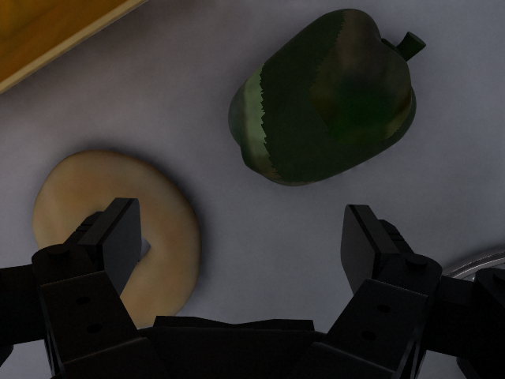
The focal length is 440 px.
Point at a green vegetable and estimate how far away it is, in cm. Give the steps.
Location: (289, 99)
Edge pixels: (250, 168), (412, 33)
Apparent span = √((412 − 250)² + (168 − 33)²) = 211 px
True span ≈ 8.8 cm
Distance from the camera = focal length × true span / apparent span = 440 × 8.8 / 211 = 18.4 cm
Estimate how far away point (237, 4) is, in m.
0.214
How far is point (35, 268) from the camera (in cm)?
10.0
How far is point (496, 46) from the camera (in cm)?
21.3
